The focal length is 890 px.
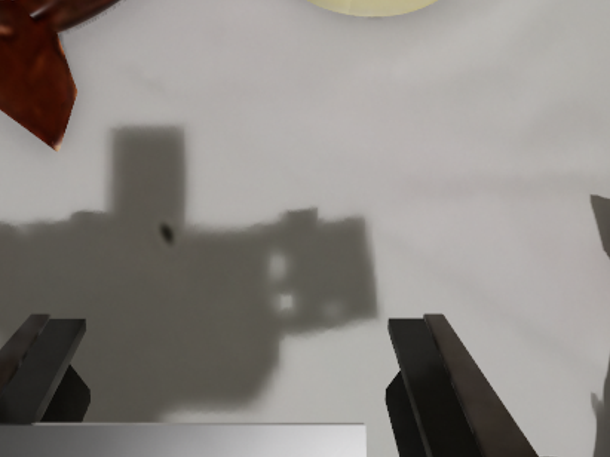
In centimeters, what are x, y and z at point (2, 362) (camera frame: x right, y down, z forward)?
(-5.6, 2.5, 16.3)

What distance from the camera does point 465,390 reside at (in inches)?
6.11

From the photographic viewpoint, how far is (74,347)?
0.577 ft

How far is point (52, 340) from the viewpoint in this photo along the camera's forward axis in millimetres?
175

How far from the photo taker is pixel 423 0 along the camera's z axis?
39.6cm

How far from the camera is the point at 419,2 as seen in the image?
1.298ft

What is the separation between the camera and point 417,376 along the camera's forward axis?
162 millimetres

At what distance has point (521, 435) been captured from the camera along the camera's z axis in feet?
0.463

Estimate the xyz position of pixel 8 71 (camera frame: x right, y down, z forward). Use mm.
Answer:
(-115, -60, 339)

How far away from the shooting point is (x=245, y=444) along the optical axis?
5.7 centimetres

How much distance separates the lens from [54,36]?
359 mm

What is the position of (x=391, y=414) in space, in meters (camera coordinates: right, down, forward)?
(0.018, 0.038, 0.184)
